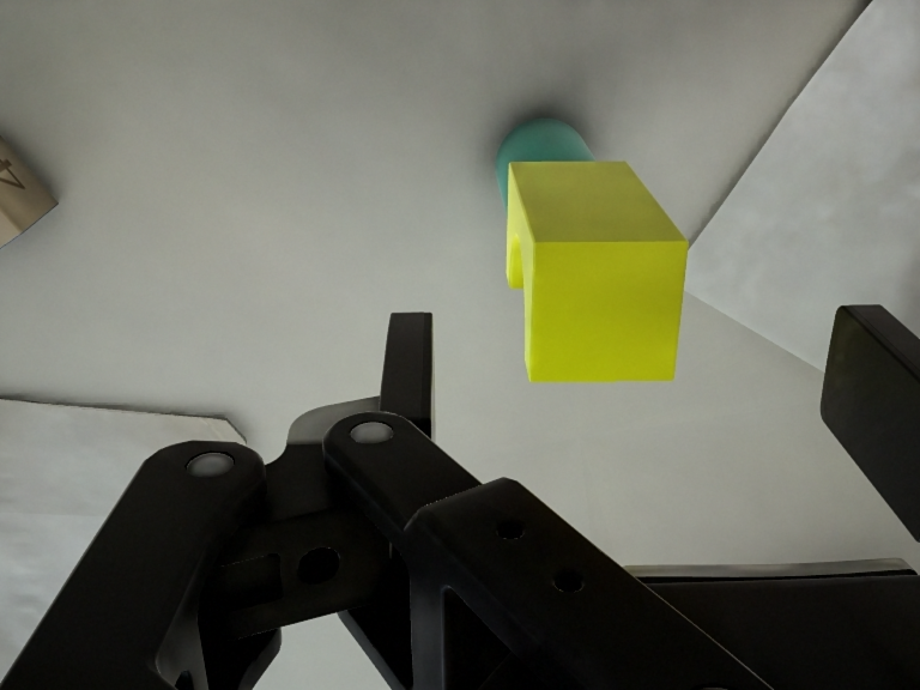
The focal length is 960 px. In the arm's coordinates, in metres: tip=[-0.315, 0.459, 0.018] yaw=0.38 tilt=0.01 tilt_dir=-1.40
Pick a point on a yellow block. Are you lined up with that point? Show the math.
Yellow block: pixel (623, 308)
Going straight down, the gripper lands at: (607, 314)
Gap right in the picture ≈ 0.003 m
Gap up in the picture ≈ 0.001 m
Picture right, in the arm's axes = (cos(yaw), sin(yaw)) = (cos(0.38), sin(0.38)) = (0.929, 0.371)
Picture up, in the arm's axes = (-sin(yaw), cos(yaw)) = (-0.371, 0.929)
Move = gap right × picture right + gap up × picture up = 0.003 × (0.929, 0.371) + 0.001 × (-0.371, 0.929) = (0.002, 0.002) m
Goal = tip + move = (-0.315, 0.459) + (0.002, 0.002) = (-0.313, 0.461) m
Distance to move = √(0.002² + 0.002²) = 0.003 m
Lined up (within 0.02 m)? 0.003 < 0.02, so yes
